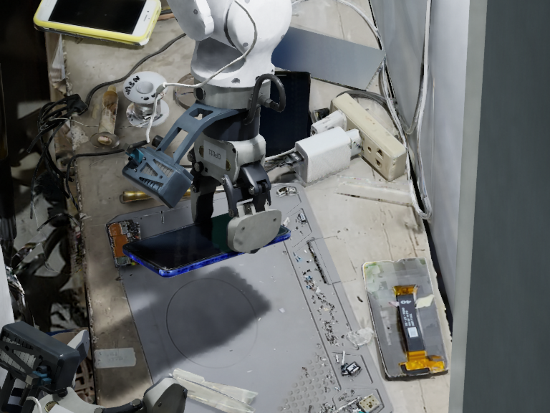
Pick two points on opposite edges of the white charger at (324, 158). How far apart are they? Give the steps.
Real size ~ 4.9 cm
Endpoints: (314, 134), (330, 173)
Size in the image = sqrt((330 - 314)**2 + (173 - 134)**2) = 42 px
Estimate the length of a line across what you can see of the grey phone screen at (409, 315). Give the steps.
Real size ~ 7.0 cm
Endpoints: (373, 323), (437, 310)
Size in the image = sqrt((437 - 373)**2 + (323 - 310)**2) = 65 px
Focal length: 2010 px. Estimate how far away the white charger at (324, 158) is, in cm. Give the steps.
Distance = focal length * real size / size in the image = 2010 * 4.9 / 42 = 234.5 cm
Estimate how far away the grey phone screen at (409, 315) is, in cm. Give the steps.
Distance = focal length * real size / size in the image = 2010 * 7.0 / 65 = 216.5 cm
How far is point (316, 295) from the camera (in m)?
2.131
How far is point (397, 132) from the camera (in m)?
2.287
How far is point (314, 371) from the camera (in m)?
2.062
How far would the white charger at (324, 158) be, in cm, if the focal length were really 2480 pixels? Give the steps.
Distance = focal length * real size / size in the image = 2480 * 4.9 / 42 = 289.3 cm
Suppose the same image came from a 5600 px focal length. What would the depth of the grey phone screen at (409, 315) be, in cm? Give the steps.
Distance = focal length * real size / size in the image = 5600 * 7.0 / 65 = 603.1 cm
